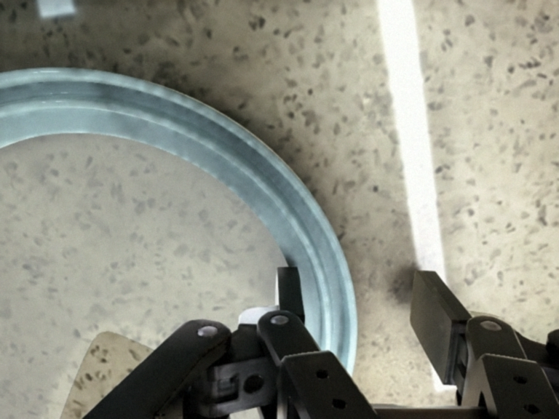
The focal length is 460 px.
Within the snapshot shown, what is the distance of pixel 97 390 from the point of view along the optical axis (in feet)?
0.609

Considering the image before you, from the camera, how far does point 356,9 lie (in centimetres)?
14.8

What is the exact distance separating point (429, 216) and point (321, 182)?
0.135 ft

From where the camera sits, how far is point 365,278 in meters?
0.173

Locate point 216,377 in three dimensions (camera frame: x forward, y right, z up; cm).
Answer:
(11.2, -1.5, -4.1)

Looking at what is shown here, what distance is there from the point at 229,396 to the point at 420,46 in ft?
0.398

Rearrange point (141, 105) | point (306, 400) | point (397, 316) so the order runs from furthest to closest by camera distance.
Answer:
point (397, 316) → point (141, 105) → point (306, 400)

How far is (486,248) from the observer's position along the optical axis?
17.0cm

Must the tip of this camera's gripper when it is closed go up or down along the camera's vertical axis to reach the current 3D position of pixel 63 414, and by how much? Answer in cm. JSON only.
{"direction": "down", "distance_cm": 5.4}

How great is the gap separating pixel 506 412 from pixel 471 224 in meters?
0.094

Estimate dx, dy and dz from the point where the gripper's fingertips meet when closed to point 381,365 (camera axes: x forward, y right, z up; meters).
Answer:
(0.014, 0.013, -0.032)

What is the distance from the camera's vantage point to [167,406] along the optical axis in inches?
3.60

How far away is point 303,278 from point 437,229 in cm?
5.2

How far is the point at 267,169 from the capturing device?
0.155 metres

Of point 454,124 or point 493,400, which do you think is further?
point 454,124

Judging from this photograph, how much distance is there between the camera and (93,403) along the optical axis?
18.7cm

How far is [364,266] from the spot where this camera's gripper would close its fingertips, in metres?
0.010

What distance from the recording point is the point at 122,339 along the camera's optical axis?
0.179 meters

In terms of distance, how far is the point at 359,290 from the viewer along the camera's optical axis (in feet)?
0.573

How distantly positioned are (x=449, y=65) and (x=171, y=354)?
4.87 inches

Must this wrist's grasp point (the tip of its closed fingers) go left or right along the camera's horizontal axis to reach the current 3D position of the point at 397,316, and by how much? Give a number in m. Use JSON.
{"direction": "right", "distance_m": 0.019}

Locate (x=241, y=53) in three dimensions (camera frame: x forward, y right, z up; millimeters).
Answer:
(151, -12, 51)

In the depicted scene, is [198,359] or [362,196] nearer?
[198,359]

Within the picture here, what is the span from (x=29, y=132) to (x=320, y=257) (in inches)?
4.16

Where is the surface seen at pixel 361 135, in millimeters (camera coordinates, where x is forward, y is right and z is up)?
(159, 28, 25)

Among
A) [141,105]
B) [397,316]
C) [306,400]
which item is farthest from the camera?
[397,316]

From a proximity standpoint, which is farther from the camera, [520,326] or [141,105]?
[520,326]
